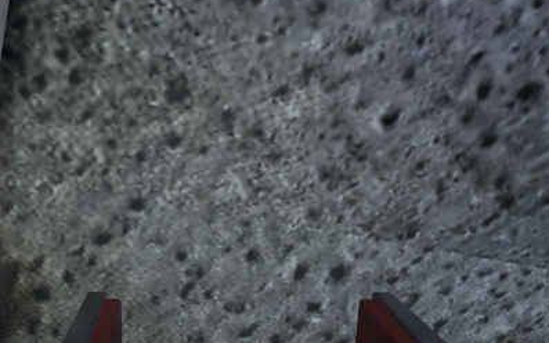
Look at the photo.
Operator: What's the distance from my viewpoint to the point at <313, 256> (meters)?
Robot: 0.236 meters
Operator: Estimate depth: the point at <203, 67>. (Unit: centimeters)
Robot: 18.4 centimeters
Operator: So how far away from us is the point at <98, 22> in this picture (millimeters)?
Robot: 166 millimeters
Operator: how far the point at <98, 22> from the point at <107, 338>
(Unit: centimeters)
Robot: 13.2 centimeters
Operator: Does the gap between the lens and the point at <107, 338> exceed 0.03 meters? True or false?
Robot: true
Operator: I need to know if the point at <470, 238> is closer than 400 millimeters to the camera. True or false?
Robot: true
